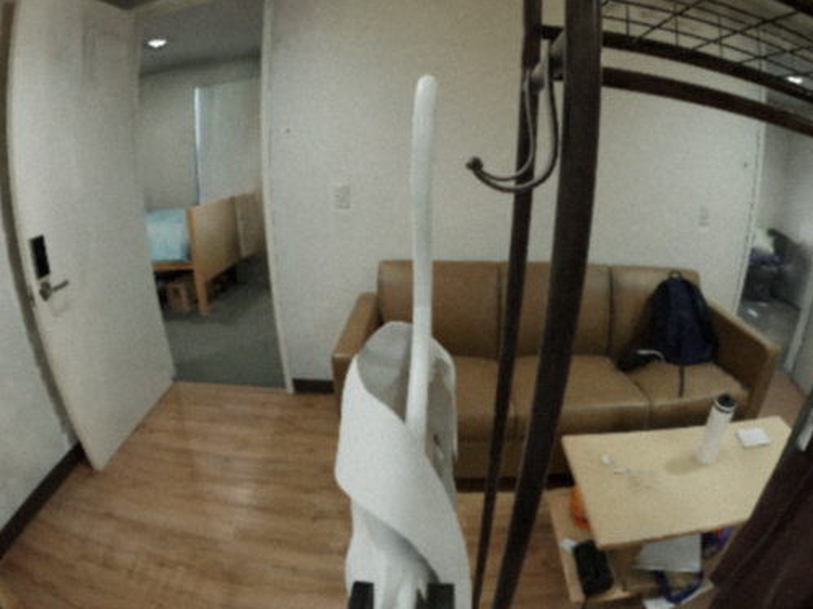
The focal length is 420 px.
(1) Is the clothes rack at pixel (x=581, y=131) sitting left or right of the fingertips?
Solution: right
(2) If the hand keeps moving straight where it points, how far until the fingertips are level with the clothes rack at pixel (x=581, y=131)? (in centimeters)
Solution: 11.0 cm
